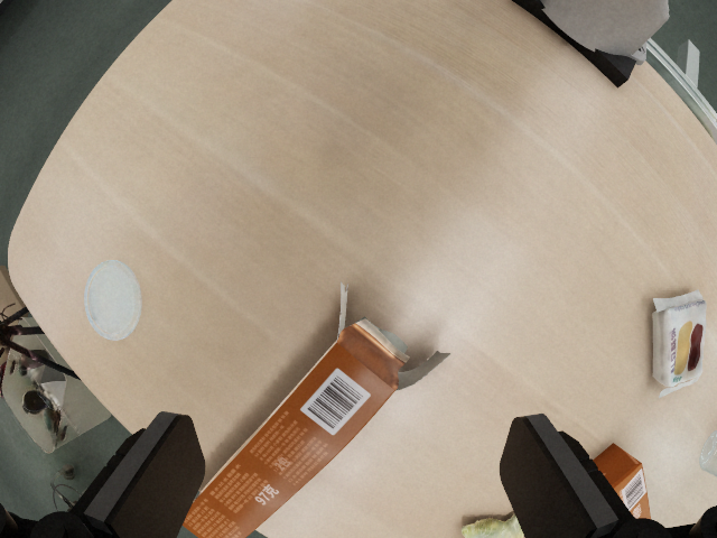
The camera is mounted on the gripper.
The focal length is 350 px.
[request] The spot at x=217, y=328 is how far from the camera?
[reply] 26.4 centimeters.
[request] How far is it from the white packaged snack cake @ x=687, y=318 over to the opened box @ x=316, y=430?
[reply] 36.0 centimeters.
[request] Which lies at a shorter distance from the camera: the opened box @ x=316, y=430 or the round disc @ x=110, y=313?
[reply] The opened box.
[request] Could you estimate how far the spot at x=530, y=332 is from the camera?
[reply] 26.4 centimeters.
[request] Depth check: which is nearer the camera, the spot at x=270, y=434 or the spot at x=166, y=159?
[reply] The spot at x=270, y=434.
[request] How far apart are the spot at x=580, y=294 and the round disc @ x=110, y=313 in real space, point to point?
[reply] 42.9 centimeters.
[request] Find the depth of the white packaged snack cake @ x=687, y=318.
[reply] 23.3 centimeters.
